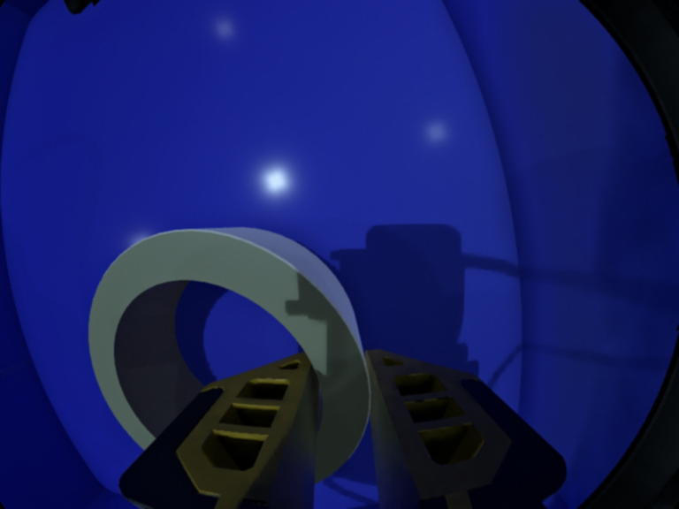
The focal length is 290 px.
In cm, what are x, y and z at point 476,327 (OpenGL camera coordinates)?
(7.1, -3.8, -13.6)

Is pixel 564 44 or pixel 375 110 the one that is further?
pixel 375 110

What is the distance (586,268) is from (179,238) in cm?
13.8

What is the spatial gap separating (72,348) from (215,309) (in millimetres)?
131

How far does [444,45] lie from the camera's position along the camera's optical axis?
120 mm

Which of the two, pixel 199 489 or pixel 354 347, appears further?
pixel 354 347

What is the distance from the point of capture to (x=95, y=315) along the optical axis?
75 mm

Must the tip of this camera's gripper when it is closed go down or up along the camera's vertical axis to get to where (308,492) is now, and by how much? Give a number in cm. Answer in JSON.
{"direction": "down", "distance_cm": 2.7}

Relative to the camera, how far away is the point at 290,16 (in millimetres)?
117

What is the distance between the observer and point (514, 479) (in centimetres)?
2.8

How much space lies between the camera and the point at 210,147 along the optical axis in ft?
0.408

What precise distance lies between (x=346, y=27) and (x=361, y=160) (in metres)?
0.076

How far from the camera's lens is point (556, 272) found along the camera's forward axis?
0.330 ft

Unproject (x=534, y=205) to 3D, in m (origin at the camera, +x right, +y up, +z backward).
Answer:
(0.087, 0.022, -0.108)

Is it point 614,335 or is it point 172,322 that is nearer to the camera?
point 614,335

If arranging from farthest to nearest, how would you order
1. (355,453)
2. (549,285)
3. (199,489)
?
(355,453) > (549,285) > (199,489)

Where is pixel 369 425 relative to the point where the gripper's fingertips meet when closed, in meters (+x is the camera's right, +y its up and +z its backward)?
(0.016, -0.058, -0.048)

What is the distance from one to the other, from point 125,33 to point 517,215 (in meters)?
0.263

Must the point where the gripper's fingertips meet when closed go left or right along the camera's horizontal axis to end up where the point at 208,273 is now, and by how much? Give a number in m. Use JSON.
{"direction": "left", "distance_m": 0.037}

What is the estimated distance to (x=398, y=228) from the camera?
130mm

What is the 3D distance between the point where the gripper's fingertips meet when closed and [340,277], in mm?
47

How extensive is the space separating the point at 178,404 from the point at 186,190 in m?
0.101

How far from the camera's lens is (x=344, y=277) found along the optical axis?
0.132 m

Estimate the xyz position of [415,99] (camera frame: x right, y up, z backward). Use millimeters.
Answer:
(37, 75, -123)

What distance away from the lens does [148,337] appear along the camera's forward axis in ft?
0.331

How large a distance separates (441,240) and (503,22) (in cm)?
10.7

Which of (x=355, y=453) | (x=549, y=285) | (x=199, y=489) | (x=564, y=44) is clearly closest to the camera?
(x=199, y=489)
